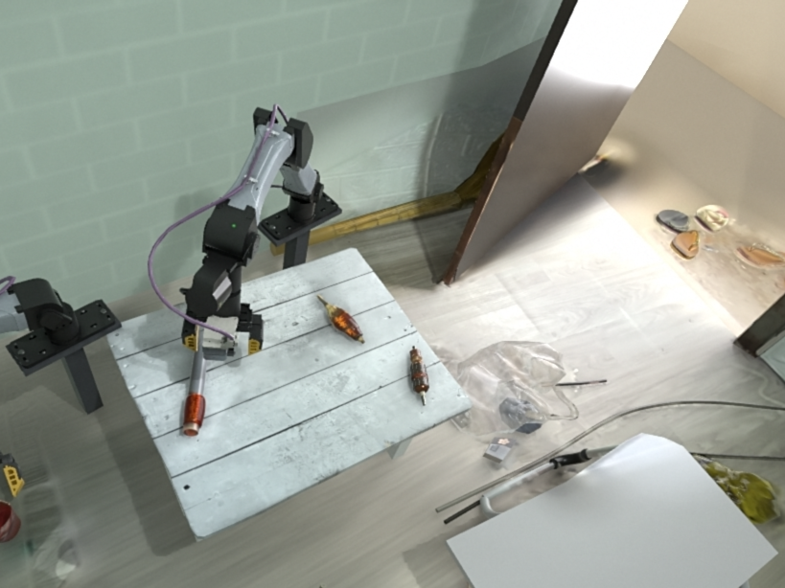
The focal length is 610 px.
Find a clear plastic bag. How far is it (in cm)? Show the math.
Location: (501, 396)
Opposite edges: (499, 342), (517, 428)
Apparent span = √((517 - 499)² + (428 - 342)²) = 88 px
Real span ≈ 24.0 cm
Depth = focal length × real span / apparent span = 610 × 24.0 / 88 = 166.4 cm
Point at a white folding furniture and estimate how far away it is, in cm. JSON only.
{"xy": [612, 527], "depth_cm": 122.0}
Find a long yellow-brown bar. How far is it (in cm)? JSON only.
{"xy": [472, 187], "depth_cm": 202.9}
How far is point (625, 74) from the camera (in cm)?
184.6
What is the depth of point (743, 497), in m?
1.534
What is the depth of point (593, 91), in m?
1.686
